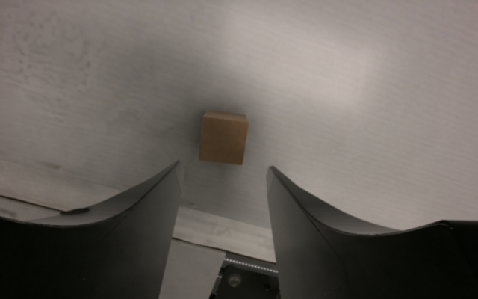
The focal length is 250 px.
1. How far in front of the end effector tip, along its axis, is the brown wood block? Tell me briefly.
Approx. 0.8 inches.
2. How much more must the gripper move forward for its fingers to be level with pixel [438, 86]? Answer in a sentence.
That'd be 2.6 inches.
3. How far to go forward till I'm level with pixel [455, 122]? Answer in a sentence.
I'd say 2.0 inches.
4. Should the hand be moved left or right to match up with pixel [406, 10]? Tell me briefly.
Confirmed: right.
5. Give me the range from the camera to pixel [406, 10]. Answer in a sentence.
Its depth is about 6.5 inches.
6. Does pixel [455, 122] appear on the right-hand side relative to the gripper?
yes
7. Relative to the gripper, how far over to the left or right is the brown wood block? Answer in a sentence.
I'd say 0.1 inches to the right.
